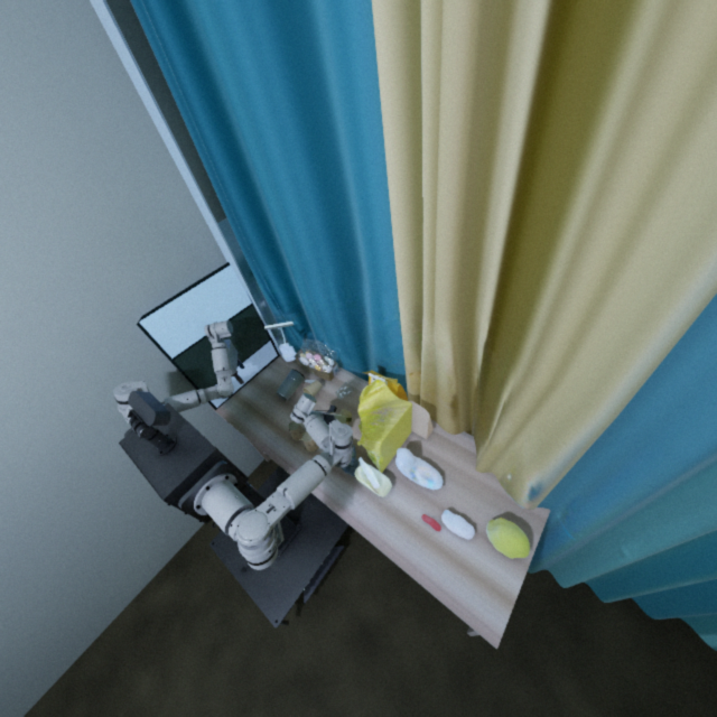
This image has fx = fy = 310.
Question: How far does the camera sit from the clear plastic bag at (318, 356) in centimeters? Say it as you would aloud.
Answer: one hundred seventy centimetres

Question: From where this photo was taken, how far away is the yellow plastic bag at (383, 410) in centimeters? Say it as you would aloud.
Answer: one hundred thirty centimetres

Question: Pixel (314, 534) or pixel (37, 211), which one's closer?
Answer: pixel (37, 211)

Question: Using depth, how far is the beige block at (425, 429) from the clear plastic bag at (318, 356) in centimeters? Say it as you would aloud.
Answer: sixty-eight centimetres

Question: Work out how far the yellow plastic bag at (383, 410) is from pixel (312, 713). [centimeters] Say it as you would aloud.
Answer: one hundred forty-three centimetres

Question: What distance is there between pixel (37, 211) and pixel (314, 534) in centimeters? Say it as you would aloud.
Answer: one hundred seventy-two centimetres

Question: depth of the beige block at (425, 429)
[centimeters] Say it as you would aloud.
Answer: one hundred thirty-seven centimetres

